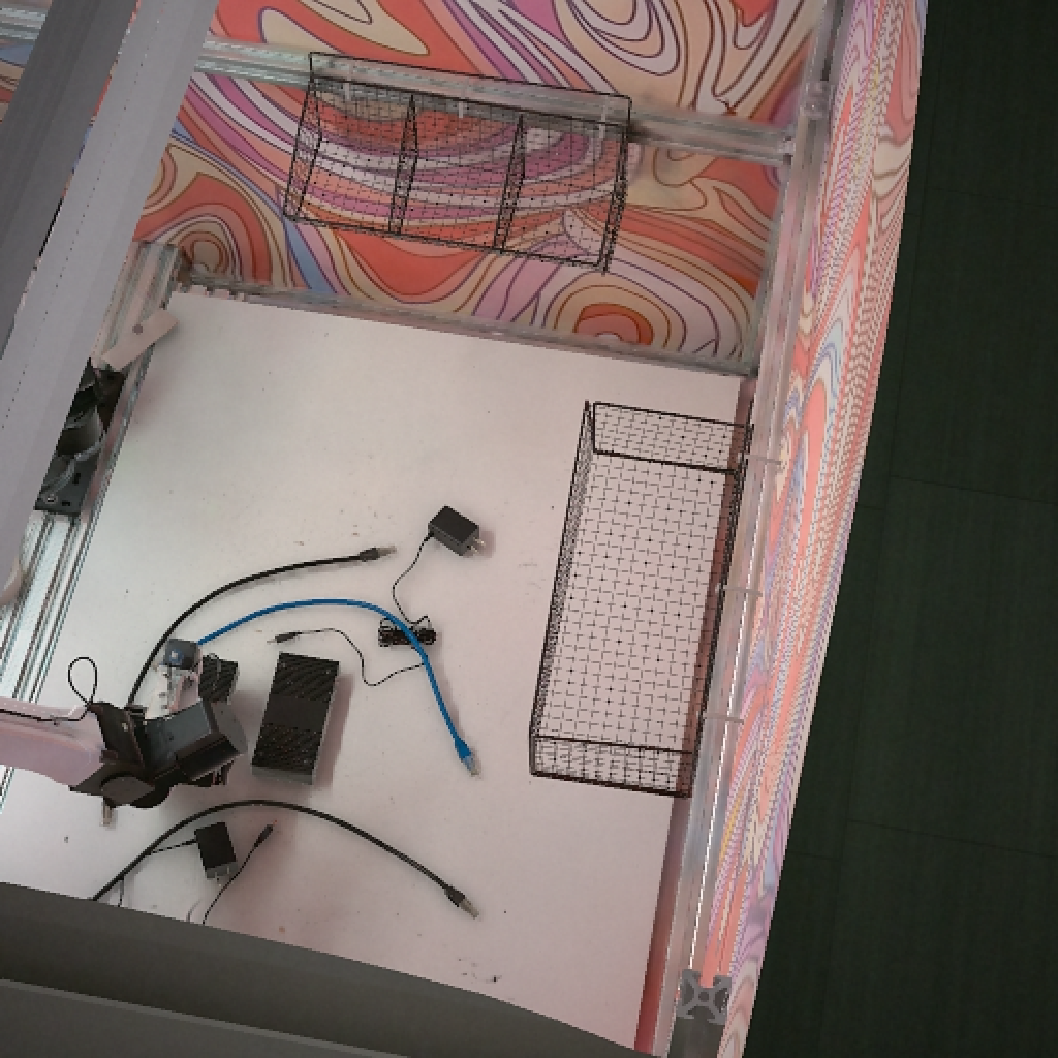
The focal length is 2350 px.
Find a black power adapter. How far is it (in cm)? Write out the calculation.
Location: (449, 519)
Opposite edges: (429, 520), (485, 543)
Size in the image = √((485 − 429)² + (543 − 520)²) = 61 px
Real size ≈ 6.8 cm
Distance from the camera = focal length × real size / size in the image = 2350 × 6.8 / 61 = 262.0 cm
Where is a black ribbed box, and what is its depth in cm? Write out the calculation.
Location: (282, 722)
Opposite edges: (280, 781), (310, 657)
Size in the image = √((310 − 280)² + (781 − 657)²) = 128 px
Real size ≈ 14.2 cm
Distance from the camera = focal length × real size / size in the image = 2350 × 14.2 / 128 = 260.7 cm
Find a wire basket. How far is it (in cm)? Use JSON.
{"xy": [713, 647], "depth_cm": 208.6}
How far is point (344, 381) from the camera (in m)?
2.785
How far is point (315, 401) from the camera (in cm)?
276.8
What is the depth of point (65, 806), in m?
2.479
